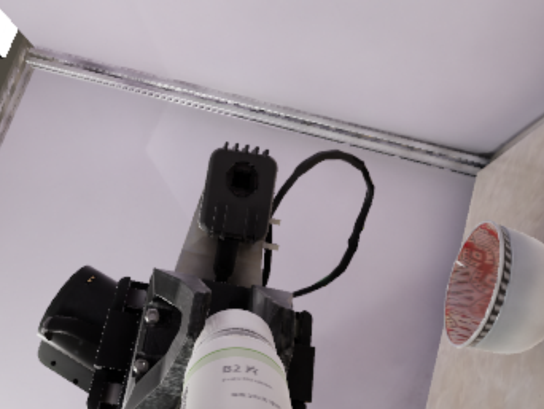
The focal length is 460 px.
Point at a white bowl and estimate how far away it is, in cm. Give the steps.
Location: (516, 323)
Endpoints: (513, 353), (542, 242)
Size in the image = √((542 − 513)² + (353 − 242)²) = 115 px
Real size ≈ 9.8 cm
Depth = focal length × real size / size in the image = 460 × 9.8 / 115 = 39.2 cm
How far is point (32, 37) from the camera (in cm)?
87.8
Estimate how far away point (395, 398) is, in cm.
73.7
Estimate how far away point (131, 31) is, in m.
0.74
